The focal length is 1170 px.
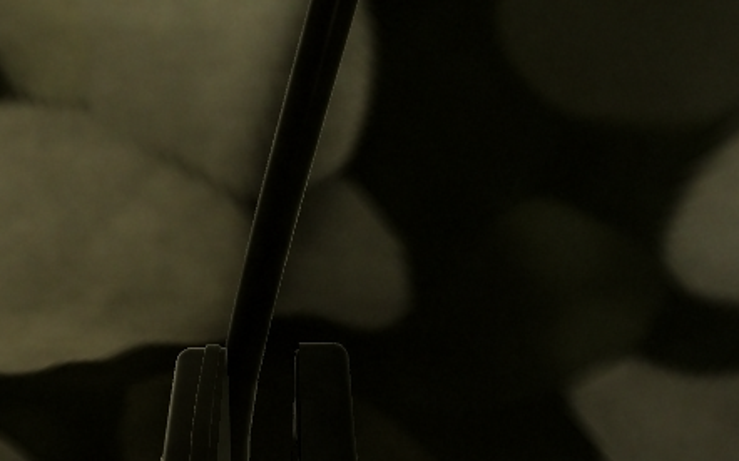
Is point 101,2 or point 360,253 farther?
point 360,253

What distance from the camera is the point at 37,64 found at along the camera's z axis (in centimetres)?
14.4

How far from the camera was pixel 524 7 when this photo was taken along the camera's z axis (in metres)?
0.142

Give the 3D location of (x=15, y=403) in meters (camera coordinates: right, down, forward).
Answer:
(-0.055, 0.027, 0.178)

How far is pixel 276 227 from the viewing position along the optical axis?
0.149 meters

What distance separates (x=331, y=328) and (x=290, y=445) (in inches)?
1.04

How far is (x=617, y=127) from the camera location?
5.87 inches

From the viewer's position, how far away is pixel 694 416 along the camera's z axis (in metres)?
0.174

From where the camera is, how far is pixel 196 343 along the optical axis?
0.541 feet

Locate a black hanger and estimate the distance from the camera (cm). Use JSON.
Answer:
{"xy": [330, 37], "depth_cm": 13.5}

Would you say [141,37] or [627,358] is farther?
[627,358]

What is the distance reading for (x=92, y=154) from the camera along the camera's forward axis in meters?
0.148

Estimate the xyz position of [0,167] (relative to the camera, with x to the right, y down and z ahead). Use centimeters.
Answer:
(-4.7, -0.8, 14.7)

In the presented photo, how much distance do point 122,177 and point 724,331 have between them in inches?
3.43

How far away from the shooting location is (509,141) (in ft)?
0.495

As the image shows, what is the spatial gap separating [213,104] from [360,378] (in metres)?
0.050

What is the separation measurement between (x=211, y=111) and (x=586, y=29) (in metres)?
0.047
